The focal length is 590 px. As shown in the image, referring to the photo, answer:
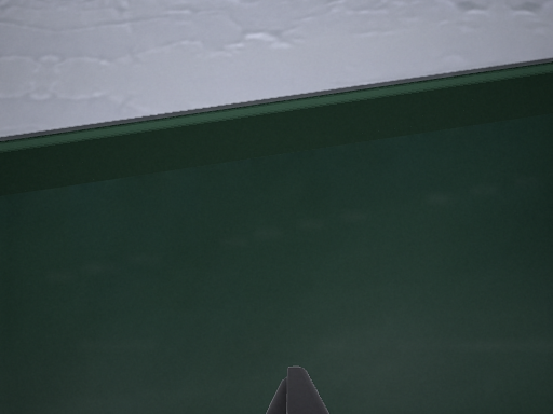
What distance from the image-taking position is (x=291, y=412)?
0.286 ft

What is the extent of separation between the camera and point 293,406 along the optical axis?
8.9cm

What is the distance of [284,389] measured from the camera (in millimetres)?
102

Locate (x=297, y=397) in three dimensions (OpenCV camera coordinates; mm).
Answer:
(3, 30, 93)

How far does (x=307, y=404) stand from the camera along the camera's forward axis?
0.295 ft

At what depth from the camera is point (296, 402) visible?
0.091 m

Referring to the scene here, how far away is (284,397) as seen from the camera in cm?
9.9

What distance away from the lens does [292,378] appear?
0.100 metres

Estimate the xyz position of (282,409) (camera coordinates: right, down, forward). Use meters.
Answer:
(0.001, 0.032, 0.094)

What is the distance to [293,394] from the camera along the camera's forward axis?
94 millimetres

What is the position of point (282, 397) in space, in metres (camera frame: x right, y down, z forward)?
(0.001, 0.032, 0.099)

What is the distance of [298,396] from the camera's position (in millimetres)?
93
